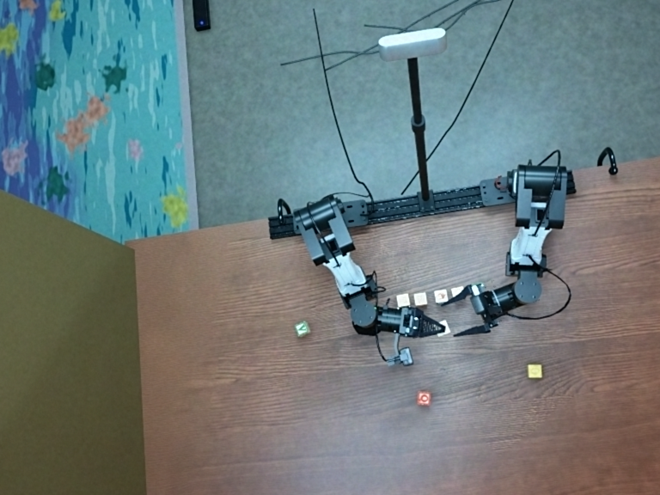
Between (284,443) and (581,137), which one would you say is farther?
(581,137)

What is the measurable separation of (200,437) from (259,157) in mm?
1267

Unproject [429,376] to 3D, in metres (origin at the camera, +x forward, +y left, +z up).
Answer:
(1.660, -0.250, -0.326)

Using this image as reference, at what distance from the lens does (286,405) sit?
5.594 ft

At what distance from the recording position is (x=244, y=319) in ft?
5.80

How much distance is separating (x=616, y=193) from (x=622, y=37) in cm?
113.1

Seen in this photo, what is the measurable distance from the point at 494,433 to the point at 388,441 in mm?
261

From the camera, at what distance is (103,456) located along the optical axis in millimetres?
1528

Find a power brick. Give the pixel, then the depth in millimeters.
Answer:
[200,10], 2794 millimeters

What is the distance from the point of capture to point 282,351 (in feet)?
5.69

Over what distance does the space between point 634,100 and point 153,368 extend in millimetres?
1949

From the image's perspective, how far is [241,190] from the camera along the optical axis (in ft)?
8.66

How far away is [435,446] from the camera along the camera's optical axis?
5.330ft

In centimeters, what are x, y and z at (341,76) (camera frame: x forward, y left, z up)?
(266.6, -4.7, 69.4)

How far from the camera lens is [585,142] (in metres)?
2.45

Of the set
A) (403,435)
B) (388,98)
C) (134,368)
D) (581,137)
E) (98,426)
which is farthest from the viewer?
(388,98)

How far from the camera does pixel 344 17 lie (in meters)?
2.72

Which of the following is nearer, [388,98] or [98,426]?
[98,426]
